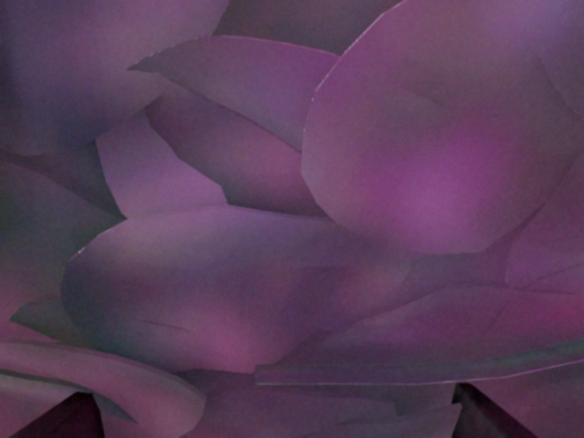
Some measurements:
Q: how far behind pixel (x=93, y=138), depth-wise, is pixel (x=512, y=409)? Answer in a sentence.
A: Subtracting the depth of pixel (x=93, y=138) from that of pixel (x=512, y=409) gives 3.0cm.
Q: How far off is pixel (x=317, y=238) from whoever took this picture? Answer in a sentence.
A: The camera depth at pixel (x=317, y=238) is 8.6cm.
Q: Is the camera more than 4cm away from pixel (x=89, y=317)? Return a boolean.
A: True
